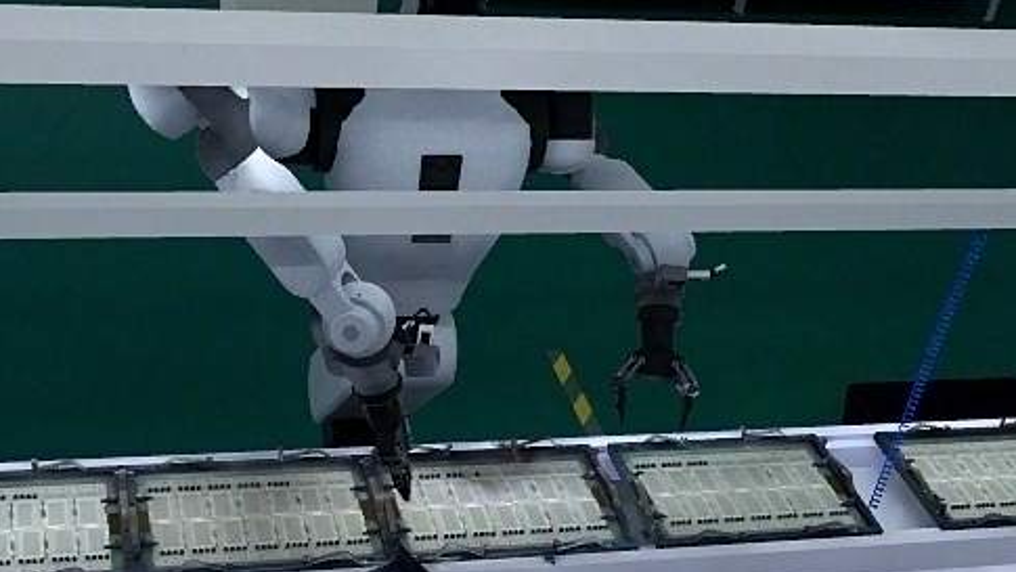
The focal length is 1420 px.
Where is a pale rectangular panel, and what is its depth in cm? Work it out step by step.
Position in the image: (482, 533)
Endpoints: (400, 510), (594, 499)
Apparent size = sqrt((594 - 400)^2 + (510 - 499)^2) = 194 px
Real size ≈ 30.4 cm
Depth = focal length * real size / apparent size = 1420 * 30.4 / 194 = 222.5 cm
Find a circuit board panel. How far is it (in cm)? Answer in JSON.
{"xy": [759, 516], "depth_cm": 216.7}
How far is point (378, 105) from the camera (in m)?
2.007
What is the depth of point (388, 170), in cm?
201.2
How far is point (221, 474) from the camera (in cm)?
212.4
